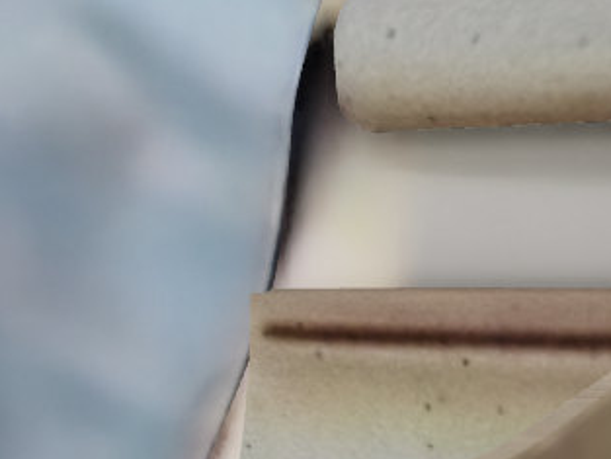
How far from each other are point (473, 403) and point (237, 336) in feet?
0.295

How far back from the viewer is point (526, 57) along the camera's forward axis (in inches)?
11.43

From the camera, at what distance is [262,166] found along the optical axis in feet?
1.160

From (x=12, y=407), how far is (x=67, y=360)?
0.038 meters

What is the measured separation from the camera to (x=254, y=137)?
0.350 m

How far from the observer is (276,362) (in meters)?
0.365

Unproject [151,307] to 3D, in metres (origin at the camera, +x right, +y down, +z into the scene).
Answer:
(-0.055, 0.028, 0.391)

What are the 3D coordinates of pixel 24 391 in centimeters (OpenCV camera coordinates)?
(-11.1, 6.4, 42.6)

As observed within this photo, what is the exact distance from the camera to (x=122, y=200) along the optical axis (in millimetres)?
384

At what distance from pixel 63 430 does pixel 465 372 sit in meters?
0.176

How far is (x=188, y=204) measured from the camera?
0.374 metres

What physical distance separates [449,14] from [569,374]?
0.341ft

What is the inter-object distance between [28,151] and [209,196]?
7.1 centimetres

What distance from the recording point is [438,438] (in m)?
0.333

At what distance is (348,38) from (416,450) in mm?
126

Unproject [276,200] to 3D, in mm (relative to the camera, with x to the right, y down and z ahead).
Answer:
(-10, -9, 355)

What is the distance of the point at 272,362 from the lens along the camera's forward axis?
0.366 m

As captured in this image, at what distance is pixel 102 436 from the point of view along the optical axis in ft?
1.356
